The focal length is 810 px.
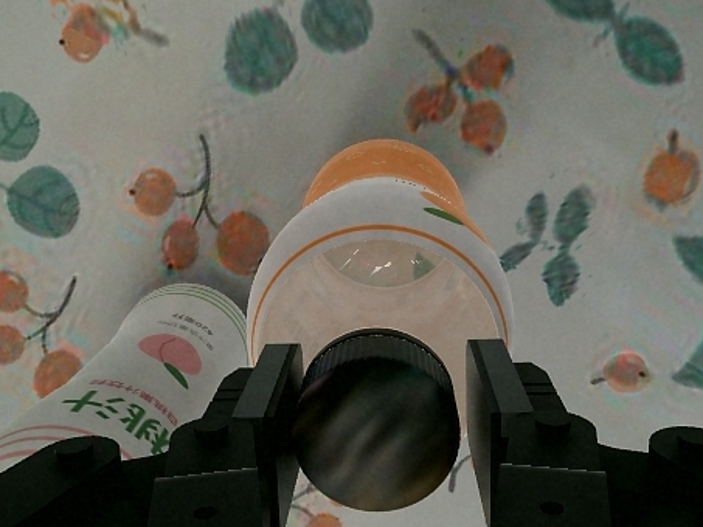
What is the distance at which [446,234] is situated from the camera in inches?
7.02

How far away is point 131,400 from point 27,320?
0.169 m

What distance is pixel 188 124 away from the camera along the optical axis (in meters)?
0.374

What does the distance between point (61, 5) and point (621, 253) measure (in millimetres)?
281

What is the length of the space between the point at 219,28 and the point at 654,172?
208mm

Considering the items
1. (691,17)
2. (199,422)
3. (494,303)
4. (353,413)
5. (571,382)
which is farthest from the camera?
(571,382)

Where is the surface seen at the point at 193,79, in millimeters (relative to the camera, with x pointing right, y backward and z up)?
(-72, -369, 84)

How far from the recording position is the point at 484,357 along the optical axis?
0.478 ft

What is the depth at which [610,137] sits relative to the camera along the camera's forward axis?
36.6 cm

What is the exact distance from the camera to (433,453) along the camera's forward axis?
0.140 m

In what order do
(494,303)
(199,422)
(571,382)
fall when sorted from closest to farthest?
(199,422)
(494,303)
(571,382)

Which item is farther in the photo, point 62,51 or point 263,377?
point 62,51

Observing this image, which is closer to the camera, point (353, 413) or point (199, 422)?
point (199, 422)

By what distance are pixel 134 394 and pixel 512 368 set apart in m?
0.161

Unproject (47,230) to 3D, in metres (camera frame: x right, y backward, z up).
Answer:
(-0.146, -0.390, 0.016)

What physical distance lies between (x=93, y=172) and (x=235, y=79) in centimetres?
8.1

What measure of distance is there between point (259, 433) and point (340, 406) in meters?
0.019

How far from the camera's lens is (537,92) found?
36.3 centimetres

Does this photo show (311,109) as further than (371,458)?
Yes

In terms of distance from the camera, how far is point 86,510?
0.107 metres

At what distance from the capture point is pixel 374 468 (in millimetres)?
142

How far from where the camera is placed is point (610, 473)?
11.2 centimetres

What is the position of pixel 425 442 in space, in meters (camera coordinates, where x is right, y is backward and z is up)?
(0.013, -0.140, -0.031)
